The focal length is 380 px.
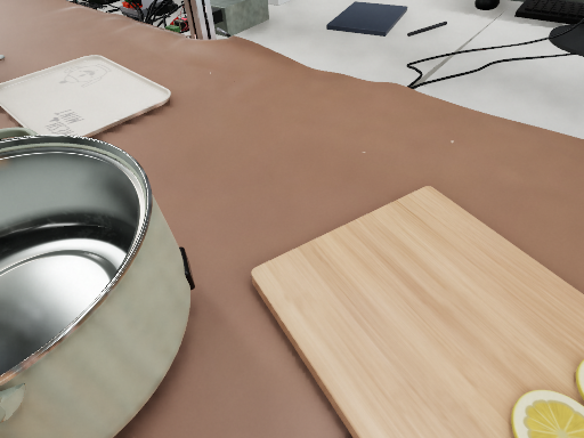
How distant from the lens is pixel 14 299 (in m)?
0.318

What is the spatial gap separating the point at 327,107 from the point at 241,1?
0.480 m

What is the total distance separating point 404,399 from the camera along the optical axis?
0.278m

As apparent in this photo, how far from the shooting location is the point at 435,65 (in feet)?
2.541

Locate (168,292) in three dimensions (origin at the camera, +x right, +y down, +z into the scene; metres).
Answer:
(-0.088, 0.052, 0.272)

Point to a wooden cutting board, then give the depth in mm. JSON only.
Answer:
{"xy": [449, 298], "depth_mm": 339}

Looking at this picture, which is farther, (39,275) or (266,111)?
(266,111)

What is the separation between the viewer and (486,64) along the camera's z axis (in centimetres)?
75.6

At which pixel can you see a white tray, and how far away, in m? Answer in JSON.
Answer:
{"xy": [49, 105], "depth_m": 0.667}

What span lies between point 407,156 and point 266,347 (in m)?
0.329

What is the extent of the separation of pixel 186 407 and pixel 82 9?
3.987ft

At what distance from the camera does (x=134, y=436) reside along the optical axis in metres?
0.285

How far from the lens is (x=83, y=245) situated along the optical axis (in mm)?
361

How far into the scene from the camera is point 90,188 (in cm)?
34.7

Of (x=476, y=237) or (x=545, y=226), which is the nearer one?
(x=476, y=237)

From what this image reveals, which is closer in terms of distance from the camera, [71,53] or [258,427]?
[258,427]

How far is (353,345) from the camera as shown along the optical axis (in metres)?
0.310

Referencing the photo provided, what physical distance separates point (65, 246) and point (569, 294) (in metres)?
0.461

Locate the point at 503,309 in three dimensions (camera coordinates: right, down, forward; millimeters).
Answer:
(182, 78, 329)
